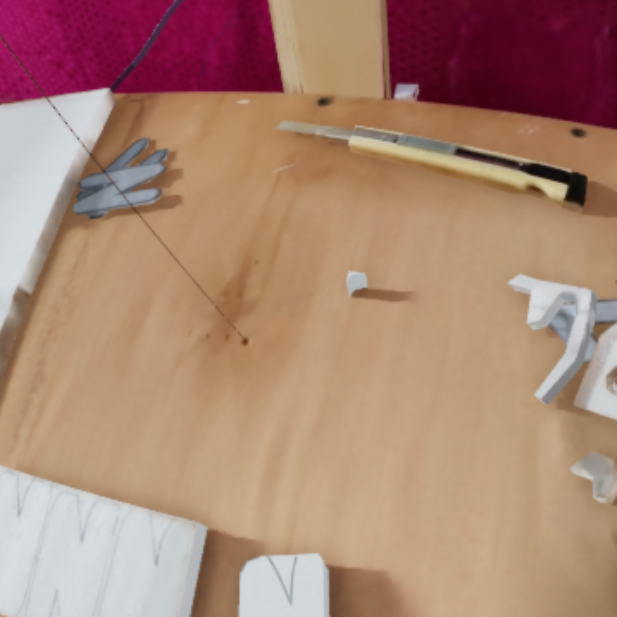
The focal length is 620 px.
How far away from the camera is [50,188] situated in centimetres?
36.1

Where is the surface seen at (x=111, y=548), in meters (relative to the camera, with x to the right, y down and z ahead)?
(-0.086, 0.097, 0.241)

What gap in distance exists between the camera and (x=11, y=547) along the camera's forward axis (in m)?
0.250

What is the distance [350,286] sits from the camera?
0.956 ft

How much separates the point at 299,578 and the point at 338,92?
284mm

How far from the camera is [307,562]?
0.224 m

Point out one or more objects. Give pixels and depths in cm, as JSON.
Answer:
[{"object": "white foam block", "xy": [92, 573], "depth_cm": 23.7}, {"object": "white foam sheet", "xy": [16, 154], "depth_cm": 38.9}]

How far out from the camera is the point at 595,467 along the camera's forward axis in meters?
0.223

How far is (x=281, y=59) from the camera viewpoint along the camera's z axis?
0.369m

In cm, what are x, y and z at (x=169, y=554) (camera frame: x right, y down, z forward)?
(-5.9, 9.7, 23.6)

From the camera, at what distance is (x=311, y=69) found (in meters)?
0.367

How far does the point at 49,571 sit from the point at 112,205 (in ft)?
0.664

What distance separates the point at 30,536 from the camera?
0.823 ft

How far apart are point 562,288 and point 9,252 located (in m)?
0.302
